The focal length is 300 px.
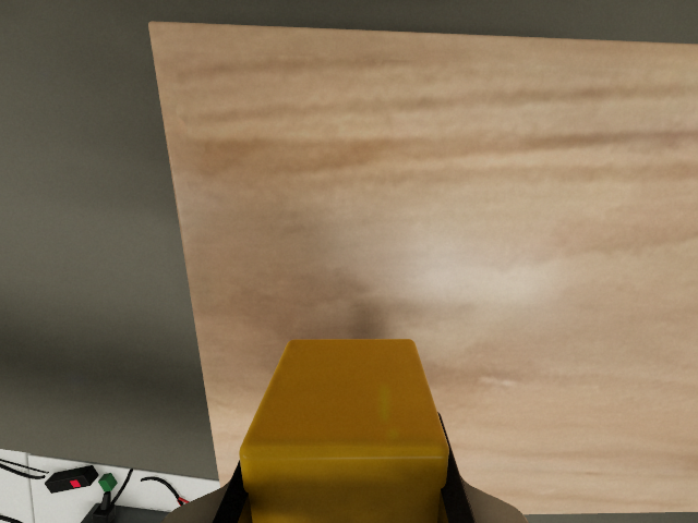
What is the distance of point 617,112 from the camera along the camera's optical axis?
11.7 cm

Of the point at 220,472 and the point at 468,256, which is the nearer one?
the point at 468,256

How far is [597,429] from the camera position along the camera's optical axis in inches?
6.45

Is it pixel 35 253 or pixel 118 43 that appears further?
pixel 35 253

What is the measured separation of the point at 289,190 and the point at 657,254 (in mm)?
175

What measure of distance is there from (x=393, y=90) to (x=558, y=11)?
0.301m

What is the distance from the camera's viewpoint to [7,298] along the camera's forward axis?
380 mm

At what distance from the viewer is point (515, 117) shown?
11.9 cm

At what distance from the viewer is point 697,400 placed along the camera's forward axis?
6.17 inches

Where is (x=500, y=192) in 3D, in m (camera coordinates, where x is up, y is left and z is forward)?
(0.031, -0.067, 0.127)

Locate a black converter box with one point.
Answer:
(70, 477)

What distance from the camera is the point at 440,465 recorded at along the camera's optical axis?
68 mm

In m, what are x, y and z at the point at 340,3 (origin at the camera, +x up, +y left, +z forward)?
(0.244, 0.006, 0.282)

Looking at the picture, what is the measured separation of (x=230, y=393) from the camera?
0.161 m

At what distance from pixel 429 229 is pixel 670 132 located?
108 mm

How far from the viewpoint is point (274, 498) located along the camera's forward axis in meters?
0.073

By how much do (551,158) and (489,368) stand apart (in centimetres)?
10.6

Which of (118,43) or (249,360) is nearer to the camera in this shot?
(249,360)
